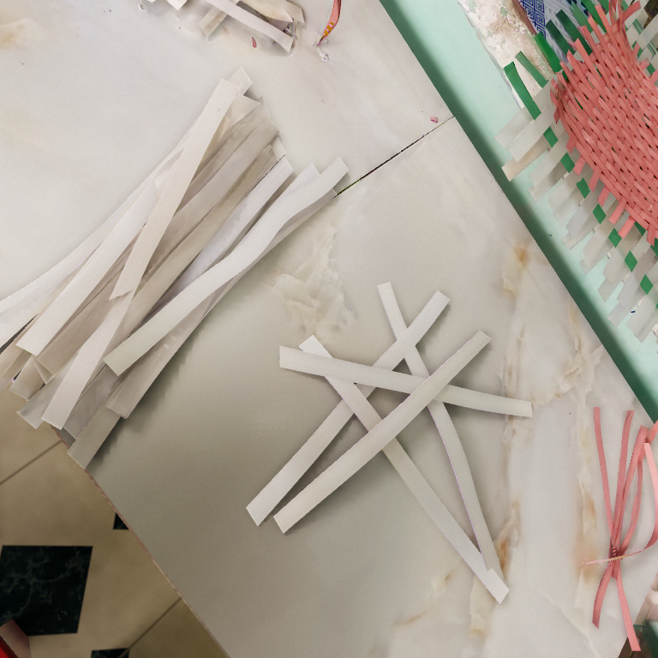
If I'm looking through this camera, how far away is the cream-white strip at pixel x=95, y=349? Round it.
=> 51 centimetres
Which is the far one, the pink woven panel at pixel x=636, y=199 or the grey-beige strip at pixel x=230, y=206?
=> The pink woven panel
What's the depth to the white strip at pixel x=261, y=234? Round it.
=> 61 centimetres
